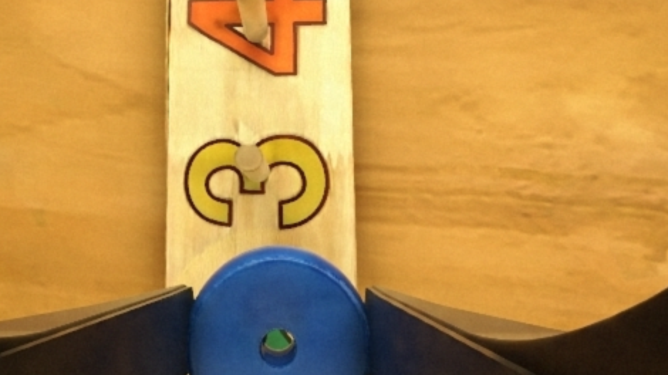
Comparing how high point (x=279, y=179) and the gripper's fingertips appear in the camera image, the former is higher.
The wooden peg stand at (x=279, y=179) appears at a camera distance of 0.154 meters.
